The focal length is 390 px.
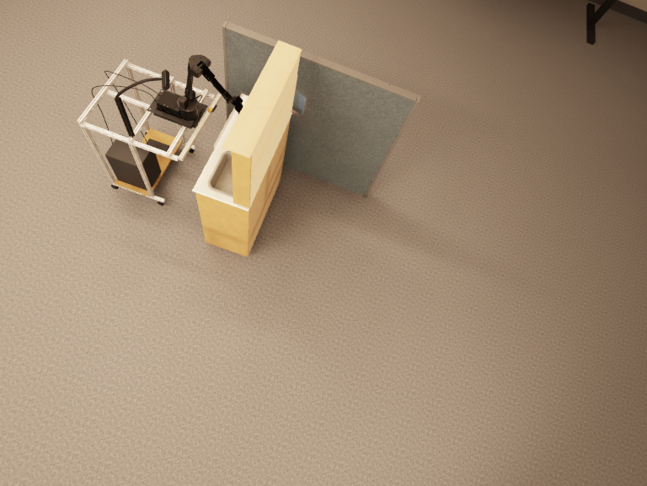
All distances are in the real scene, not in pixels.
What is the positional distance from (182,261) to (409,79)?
2.40m

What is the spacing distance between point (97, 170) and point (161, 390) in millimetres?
1438

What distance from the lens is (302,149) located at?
256.7cm

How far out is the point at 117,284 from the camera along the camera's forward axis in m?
2.26

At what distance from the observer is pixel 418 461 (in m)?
2.19

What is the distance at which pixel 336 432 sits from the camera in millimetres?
2169

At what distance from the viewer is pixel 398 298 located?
255.4 cm

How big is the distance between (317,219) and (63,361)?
164.3 centimetres

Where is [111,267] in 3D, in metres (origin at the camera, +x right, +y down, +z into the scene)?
(-1.231, 0.144, 2.292)

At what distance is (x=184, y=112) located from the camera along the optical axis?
1.96 m

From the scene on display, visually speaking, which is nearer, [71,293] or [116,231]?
[71,293]

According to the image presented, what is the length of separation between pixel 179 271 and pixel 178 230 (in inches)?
10.54

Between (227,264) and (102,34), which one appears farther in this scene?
(102,34)

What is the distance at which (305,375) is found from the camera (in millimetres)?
2258

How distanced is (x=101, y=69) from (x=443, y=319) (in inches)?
116.00

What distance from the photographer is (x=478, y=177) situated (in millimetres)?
3088

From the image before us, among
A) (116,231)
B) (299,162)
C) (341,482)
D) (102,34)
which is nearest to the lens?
(341,482)

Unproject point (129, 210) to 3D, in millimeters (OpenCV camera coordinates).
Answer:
(-1205, -201, 2449)

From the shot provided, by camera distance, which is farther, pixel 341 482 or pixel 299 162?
pixel 299 162

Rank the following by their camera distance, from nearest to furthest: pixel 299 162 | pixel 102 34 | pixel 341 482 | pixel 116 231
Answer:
1. pixel 341 482
2. pixel 116 231
3. pixel 299 162
4. pixel 102 34

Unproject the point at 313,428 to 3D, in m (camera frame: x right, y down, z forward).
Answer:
(-0.053, 1.010, 2.156)

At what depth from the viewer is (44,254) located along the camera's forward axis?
2251 mm

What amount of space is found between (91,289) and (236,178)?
1203mm
